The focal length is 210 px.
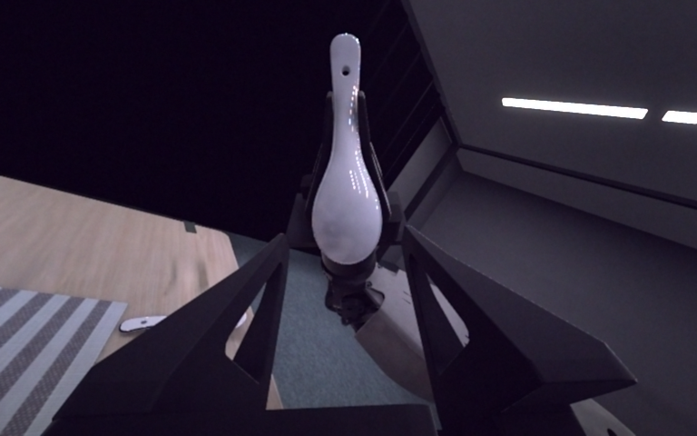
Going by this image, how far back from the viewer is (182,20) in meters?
0.840

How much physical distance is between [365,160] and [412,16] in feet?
5.893

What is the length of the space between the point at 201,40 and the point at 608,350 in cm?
133.4

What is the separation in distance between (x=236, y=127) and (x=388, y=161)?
1.210 metres

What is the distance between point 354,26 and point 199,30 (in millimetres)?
794

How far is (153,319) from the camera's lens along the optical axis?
25.0cm

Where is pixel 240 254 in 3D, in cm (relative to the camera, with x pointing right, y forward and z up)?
(-84.9, 163.2, -28.8)

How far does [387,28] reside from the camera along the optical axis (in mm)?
1307

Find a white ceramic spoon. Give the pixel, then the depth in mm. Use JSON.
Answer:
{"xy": [345, 219], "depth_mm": 113}

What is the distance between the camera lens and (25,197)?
30.2cm

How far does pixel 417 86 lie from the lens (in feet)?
5.371

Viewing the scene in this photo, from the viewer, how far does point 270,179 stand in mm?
1332

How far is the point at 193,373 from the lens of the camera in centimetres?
4.8

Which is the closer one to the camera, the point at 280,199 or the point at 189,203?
the point at 189,203

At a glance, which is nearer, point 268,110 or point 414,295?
point 414,295

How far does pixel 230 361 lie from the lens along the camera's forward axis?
6.1 centimetres

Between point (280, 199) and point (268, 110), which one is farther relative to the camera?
point (280, 199)

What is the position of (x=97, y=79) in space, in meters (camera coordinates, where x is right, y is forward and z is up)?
(-0.957, 0.795, 0.528)
